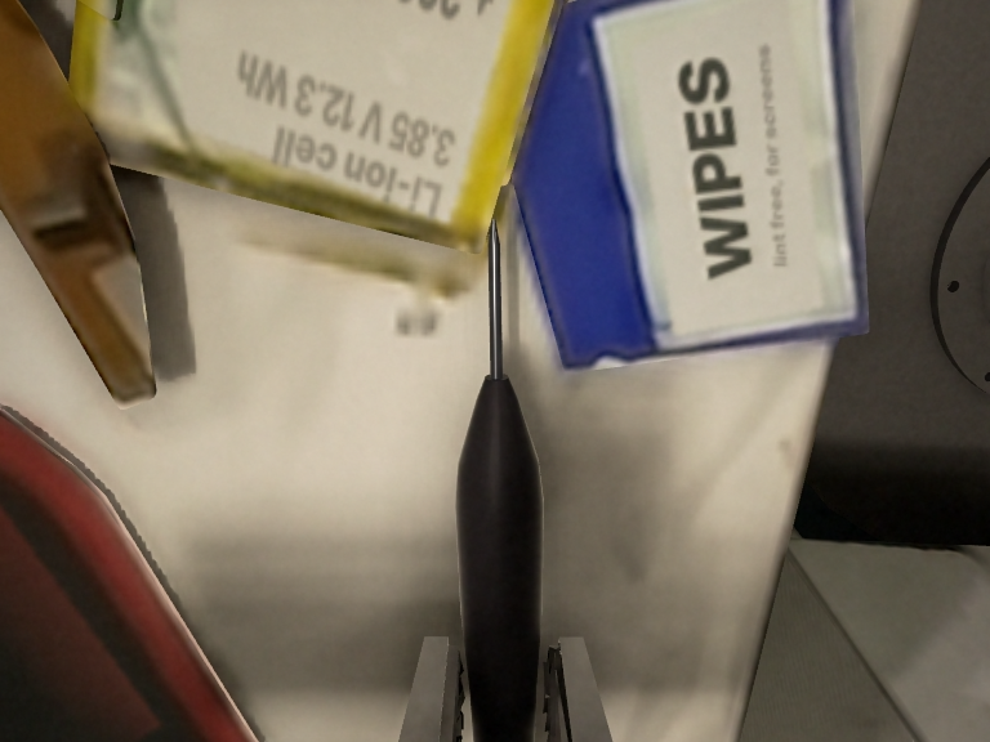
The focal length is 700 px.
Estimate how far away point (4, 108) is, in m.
0.099
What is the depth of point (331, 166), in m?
0.101
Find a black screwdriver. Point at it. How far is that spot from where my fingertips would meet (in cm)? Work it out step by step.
Where the fingertips would meet: at (503, 676), depth ~ 13.0 cm
Black screwdriver: at (495, 531), depth ~ 10.7 cm
Forward = object depth - fingertip depth = 10.7 - 13.0 = -2.3 cm
Right of the fingertips ~ -0.1 cm
Down from the fingertips ~ -3.2 cm
Distance = sqrt(forward**2 + right**2 + down**2) = sqrt((-2.3)**2 + (-0.1)**2 + (-3.2)**2) = 3.9 cm
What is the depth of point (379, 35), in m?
0.095
